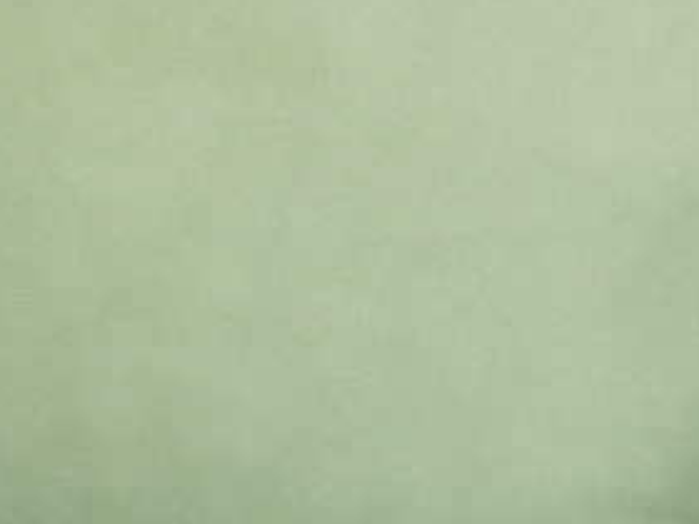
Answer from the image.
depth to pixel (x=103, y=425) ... 3.4 in
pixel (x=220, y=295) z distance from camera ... 3.3 in
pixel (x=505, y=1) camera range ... 3.0 in
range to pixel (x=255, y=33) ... 3.0 in
